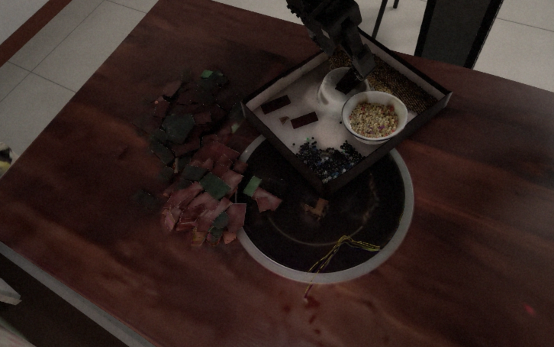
<question>Who's closer to the camera, the green offcut at x=216, y=183 or the shallow rectangular tray at x=308, y=78?</question>
<answer>That would be the green offcut.</answer>
<question>For the log: distance between the spot at x=449, y=10 and the spot at x=397, y=176 (cm)?</question>
<answer>I'd say 44.2 cm.</answer>
<question>If I'm looking through this camera, how far away is the large round black board at x=268, y=231 (cm)?</question>
<answer>Maybe 65.5 cm.</answer>
<question>Find the depth of the spot at x=120, y=334. In cm, please.</question>
<answer>Its depth is about 66.5 cm.</answer>
<question>How far away does the white bowl at x=393, y=99 sit from the point where this was shot (cm)?</question>
<answer>Depth: 69.6 cm.</answer>
<question>Is it the spot at x=203, y=161 or the spot at x=134, y=0 that's closer to the camera?</question>
<answer>the spot at x=203, y=161</answer>
<question>Depth of the spot at x=281, y=11 from the viewer (cm)?</question>
<answer>201.6 cm from the camera.</answer>
<question>farther from camera: the spot at x=397, y=176 than the spot at x=468, y=27? True or false?</question>
<answer>False</answer>
